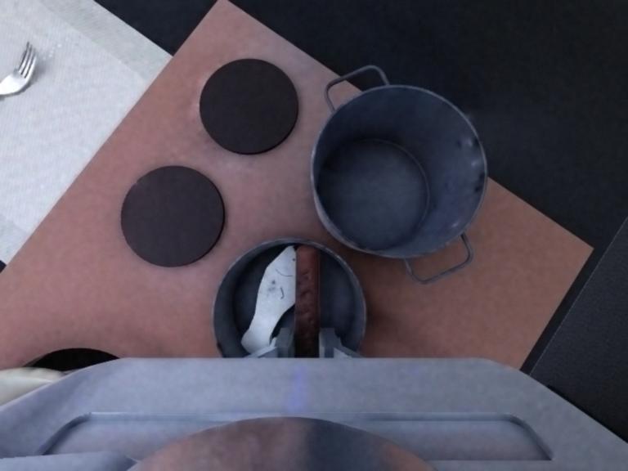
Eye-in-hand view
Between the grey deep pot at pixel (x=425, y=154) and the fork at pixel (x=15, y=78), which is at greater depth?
the fork
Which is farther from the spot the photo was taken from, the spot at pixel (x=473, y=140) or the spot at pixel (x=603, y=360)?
the spot at pixel (x=603, y=360)
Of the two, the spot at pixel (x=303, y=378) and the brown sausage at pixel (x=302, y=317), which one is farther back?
the brown sausage at pixel (x=302, y=317)
